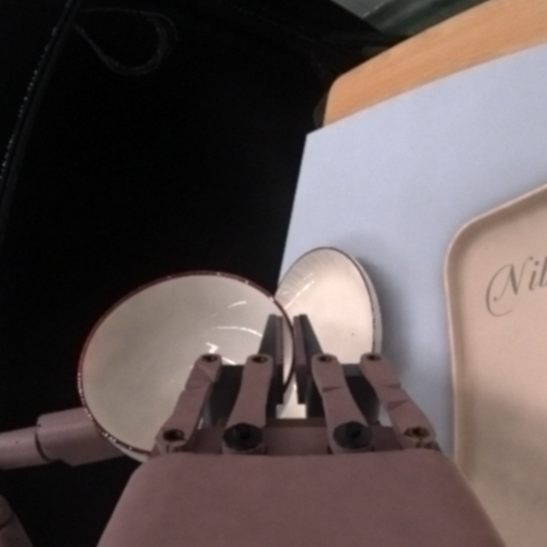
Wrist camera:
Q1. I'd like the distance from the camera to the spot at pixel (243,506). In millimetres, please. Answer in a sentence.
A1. From the lens, the spot at pixel (243,506) is about 64 millimeters away.

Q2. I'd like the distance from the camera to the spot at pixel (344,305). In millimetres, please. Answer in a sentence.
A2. From the lens, the spot at pixel (344,305) is about 360 millimeters away.

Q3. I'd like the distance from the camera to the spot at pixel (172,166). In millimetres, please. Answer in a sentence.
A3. From the lens, the spot at pixel (172,166) is about 1257 millimeters away.

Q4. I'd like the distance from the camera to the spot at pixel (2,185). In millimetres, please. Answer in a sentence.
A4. From the lens, the spot at pixel (2,185) is about 832 millimeters away.

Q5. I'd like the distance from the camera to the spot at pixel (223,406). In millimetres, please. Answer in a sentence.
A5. From the lens, the spot at pixel (223,406) is about 138 millimeters away.

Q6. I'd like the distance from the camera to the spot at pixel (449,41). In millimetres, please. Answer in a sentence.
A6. From the lens, the spot at pixel (449,41) is about 320 millimeters away.

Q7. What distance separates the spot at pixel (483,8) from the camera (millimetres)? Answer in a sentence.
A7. Seen from the camera, the spot at pixel (483,8) lies at a depth of 280 millimeters.

